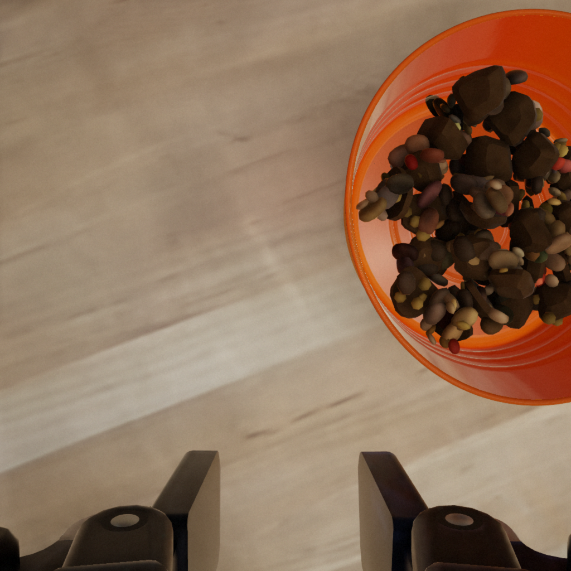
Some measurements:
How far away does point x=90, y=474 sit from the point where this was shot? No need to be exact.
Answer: I'd say 23cm.
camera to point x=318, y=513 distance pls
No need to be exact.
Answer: It's roughly 24cm from the lens.
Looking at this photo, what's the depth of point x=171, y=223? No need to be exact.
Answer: The depth is 23cm.
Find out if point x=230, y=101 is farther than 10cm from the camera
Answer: Yes
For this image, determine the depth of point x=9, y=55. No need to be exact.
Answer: Around 22cm.
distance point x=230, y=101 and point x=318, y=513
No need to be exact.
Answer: Approximately 15cm.
